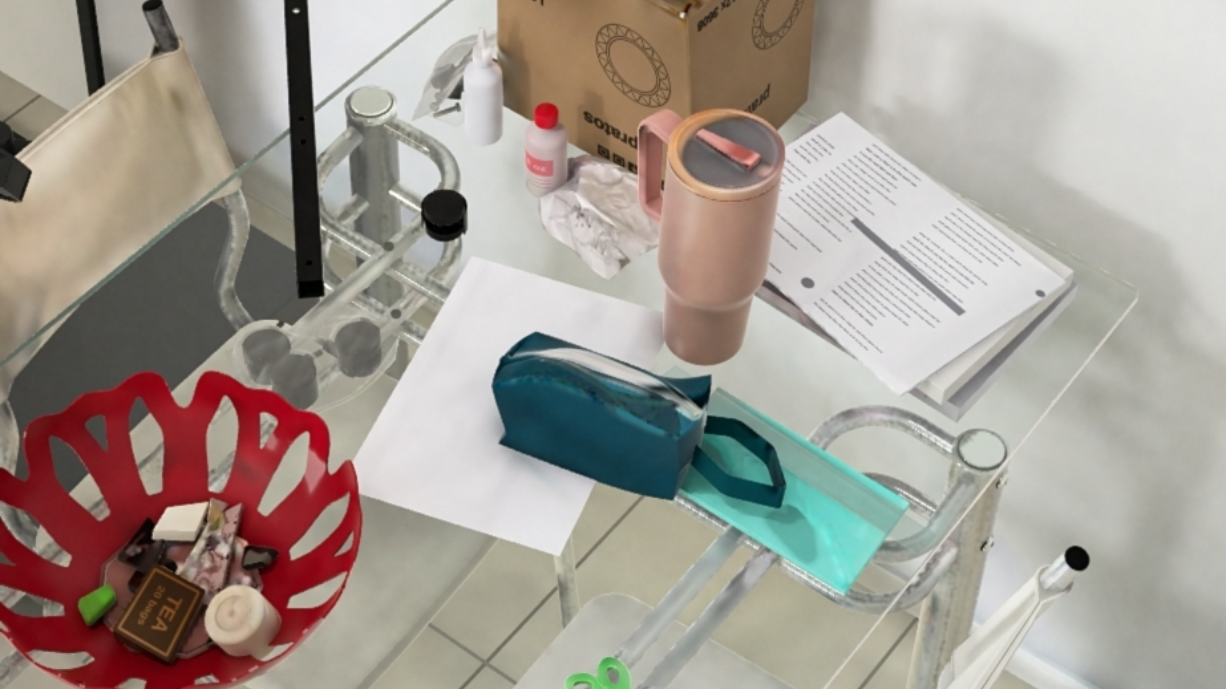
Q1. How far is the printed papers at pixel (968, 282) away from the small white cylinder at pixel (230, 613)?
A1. Best guess: 0.74 metres.

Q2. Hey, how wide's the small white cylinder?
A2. Looks like 0.06 metres.

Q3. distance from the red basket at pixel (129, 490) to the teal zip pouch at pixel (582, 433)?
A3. Somewhere around 0.39 metres.

